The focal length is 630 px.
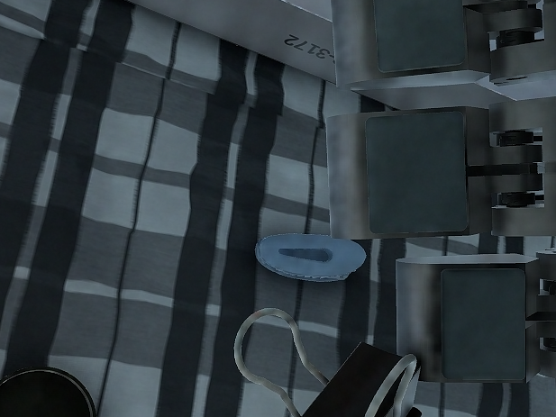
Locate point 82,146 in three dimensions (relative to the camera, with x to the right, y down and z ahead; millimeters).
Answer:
(-64, -20, 204)

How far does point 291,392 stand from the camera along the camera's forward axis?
211mm

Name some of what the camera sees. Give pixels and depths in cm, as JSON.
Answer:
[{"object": "blue hair clip", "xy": [305, 255], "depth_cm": 22.0}, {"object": "black binder clip", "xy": [385, 400], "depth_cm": 11.9}]

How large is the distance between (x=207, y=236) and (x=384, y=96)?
9.5 centimetres

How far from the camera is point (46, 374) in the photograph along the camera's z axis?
0.596ft

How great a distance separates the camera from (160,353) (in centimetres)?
19.8

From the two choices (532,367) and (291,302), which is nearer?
(532,367)

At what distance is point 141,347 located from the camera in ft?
0.647

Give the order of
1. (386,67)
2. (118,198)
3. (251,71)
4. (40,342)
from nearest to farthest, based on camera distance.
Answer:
(386,67)
(40,342)
(118,198)
(251,71)

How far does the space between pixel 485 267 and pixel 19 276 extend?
5.17 inches

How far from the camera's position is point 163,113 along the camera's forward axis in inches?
8.63

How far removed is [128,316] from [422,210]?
4.47 inches

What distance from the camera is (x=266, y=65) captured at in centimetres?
24.4

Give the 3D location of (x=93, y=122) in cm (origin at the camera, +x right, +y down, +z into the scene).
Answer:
(-6.2, -2.9, 21.1)

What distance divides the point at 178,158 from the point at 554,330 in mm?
132

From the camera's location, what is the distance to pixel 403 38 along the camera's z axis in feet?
0.373

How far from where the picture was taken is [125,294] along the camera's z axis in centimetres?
19.9

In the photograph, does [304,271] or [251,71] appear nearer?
[304,271]
